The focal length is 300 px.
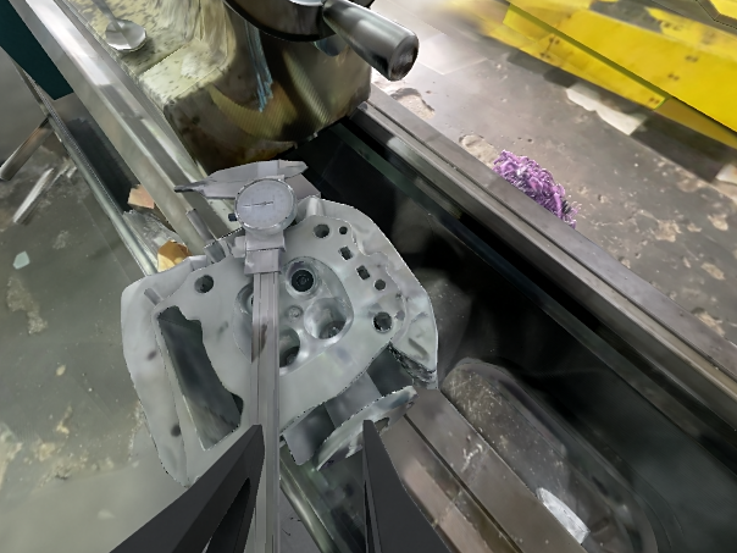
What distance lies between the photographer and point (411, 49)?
0.167 m

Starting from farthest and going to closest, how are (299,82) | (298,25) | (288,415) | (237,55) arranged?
1. (299,82)
2. (237,55)
3. (298,25)
4. (288,415)

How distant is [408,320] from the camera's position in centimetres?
18.6

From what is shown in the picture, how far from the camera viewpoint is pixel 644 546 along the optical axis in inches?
25.00

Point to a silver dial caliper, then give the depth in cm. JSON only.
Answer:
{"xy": [264, 193], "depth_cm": 18.6}

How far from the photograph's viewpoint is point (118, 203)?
85.0 centimetres

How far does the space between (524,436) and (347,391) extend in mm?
662

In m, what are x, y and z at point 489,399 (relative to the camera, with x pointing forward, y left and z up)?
(0.713, -0.271, -0.274)

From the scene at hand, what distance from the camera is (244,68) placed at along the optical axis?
0.821ft

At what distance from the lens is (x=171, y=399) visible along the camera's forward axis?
0.545ft

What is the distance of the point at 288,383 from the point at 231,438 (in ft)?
0.123

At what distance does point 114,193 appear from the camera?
0.862m

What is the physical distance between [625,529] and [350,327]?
2.709 ft

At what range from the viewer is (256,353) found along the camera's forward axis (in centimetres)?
16.5

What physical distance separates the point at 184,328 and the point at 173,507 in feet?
0.524

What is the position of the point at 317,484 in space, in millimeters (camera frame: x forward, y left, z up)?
(633, 107, -418)

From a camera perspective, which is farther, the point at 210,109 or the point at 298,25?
the point at 210,109

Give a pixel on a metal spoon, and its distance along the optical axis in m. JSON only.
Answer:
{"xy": [134, 33], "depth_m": 0.258}
